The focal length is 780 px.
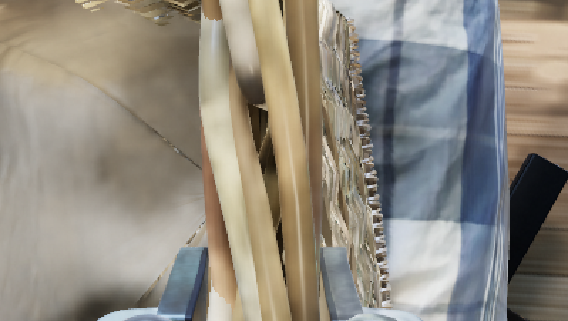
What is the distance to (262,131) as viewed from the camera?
0.532 ft

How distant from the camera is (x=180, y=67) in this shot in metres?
0.65

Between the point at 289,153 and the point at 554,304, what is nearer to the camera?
the point at 289,153

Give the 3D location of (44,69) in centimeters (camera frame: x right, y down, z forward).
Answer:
(-19.0, -7.2, 61.9)

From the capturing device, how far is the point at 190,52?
2.108 ft

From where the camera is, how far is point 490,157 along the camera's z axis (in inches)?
28.94

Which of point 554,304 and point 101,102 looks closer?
point 101,102

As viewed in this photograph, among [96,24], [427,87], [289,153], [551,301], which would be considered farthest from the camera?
[551,301]

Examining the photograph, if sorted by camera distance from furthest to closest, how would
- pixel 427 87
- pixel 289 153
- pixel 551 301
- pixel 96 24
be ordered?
pixel 551 301 > pixel 427 87 > pixel 96 24 > pixel 289 153

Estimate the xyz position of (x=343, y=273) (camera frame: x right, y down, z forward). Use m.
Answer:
(0.012, 0.023, 0.159)

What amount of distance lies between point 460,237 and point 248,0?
0.58 meters

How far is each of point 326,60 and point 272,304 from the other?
16.70 inches

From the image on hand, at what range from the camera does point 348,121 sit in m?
0.59

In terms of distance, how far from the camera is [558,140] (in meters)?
1.39

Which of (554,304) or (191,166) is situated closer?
(191,166)

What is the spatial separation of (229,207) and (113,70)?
0.54 m

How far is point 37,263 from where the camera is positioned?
0.59m

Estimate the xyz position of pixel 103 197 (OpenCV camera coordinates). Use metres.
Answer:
(-0.153, 0.031, 0.659)

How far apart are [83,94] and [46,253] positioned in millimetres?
140

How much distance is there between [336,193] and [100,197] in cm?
28.1

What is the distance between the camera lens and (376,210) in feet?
2.08

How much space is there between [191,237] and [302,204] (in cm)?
52.6

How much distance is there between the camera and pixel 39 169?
23.71 inches
